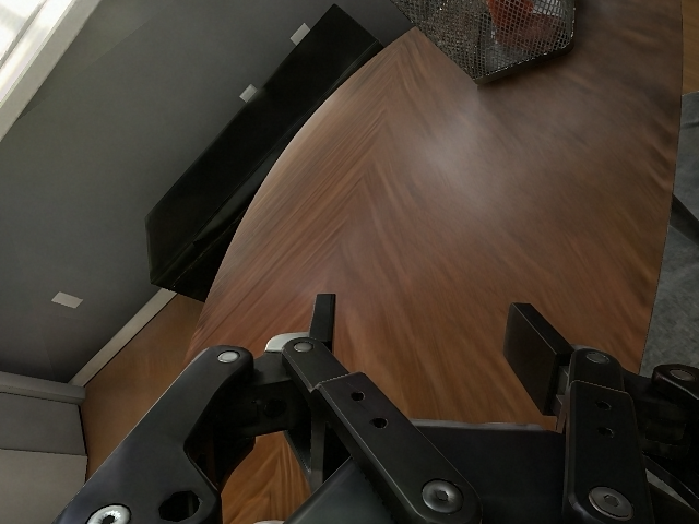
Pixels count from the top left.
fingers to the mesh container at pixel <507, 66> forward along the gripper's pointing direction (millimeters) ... 172
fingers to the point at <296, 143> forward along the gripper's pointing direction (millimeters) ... 329
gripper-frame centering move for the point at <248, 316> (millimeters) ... left: 117, down: 97
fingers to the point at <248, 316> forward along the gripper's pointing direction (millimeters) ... 213
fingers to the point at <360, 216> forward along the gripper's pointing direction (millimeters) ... 193
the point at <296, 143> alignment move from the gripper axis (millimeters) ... left: 81, up: 48
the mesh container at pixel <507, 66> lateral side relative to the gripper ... right
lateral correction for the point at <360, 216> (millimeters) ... left: 16
